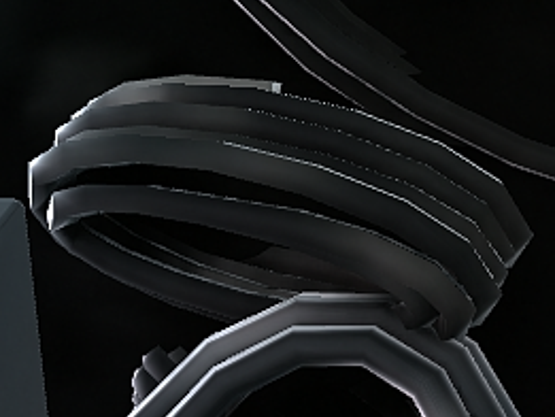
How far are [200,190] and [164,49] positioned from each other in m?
0.017

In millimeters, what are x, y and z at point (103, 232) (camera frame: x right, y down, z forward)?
(-19, 3, 137)

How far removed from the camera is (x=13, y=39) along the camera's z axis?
145 mm

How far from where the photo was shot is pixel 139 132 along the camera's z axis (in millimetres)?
121

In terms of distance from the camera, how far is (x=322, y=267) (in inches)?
5.08

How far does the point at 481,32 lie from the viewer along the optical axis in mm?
136

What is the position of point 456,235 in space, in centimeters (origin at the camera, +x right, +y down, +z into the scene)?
(1.6, 0.2, 10.7)

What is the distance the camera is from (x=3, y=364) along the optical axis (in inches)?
2.81

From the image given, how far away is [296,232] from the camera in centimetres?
11.0

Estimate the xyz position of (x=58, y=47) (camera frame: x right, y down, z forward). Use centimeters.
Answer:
(-2.5, -1.8, 14.2)

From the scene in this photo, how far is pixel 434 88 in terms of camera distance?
0.438ft

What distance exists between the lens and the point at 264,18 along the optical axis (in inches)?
5.13

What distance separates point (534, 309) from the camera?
0.409ft

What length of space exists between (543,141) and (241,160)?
0.036 metres

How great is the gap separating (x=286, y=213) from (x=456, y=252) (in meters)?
0.016
